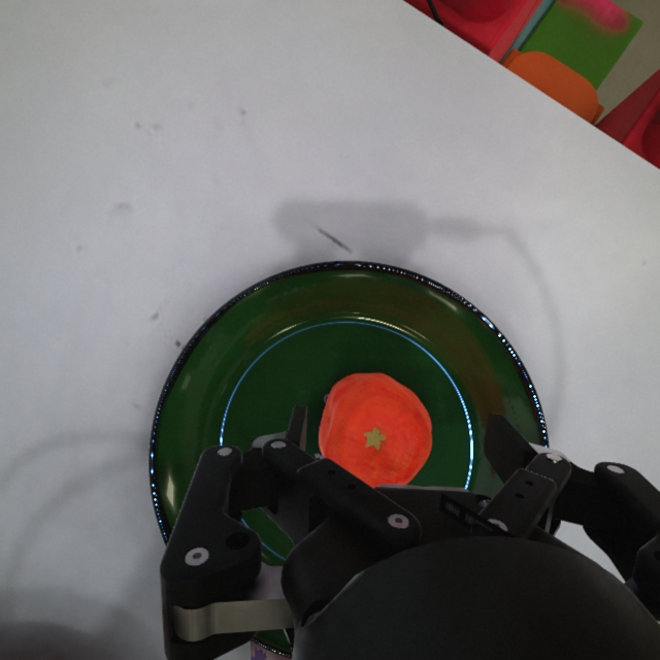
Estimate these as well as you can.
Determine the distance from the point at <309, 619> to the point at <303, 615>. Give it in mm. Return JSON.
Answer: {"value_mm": 2}
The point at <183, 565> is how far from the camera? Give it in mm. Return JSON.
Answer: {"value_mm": 93}
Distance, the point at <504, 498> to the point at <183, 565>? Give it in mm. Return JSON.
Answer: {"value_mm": 88}
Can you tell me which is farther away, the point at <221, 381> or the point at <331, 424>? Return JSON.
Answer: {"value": "point at <221, 381>"}
